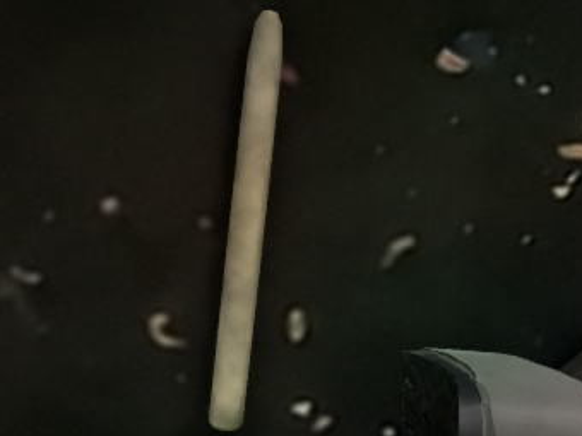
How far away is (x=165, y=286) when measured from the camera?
0.587 ft

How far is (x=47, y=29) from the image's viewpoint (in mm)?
174

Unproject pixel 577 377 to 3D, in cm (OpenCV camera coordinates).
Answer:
(4.8, 2.7, 17.0)

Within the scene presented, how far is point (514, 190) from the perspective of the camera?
176mm

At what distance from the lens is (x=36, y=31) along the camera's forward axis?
0.174 meters

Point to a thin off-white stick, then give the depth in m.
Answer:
(245, 214), 0.171 m

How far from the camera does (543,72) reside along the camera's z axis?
174 millimetres

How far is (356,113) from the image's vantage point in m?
0.175

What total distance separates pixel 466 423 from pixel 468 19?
3.27 inches

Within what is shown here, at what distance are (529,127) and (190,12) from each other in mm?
61

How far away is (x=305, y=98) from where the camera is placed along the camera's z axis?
0.175 m

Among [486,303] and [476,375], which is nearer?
[476,375]

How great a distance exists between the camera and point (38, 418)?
18.2 centimetres

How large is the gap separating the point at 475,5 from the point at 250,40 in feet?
0.125

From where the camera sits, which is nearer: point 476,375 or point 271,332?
point 476,375

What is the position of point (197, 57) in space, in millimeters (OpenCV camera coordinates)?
(-16, -27, 174)

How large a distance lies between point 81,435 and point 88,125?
0.182ft
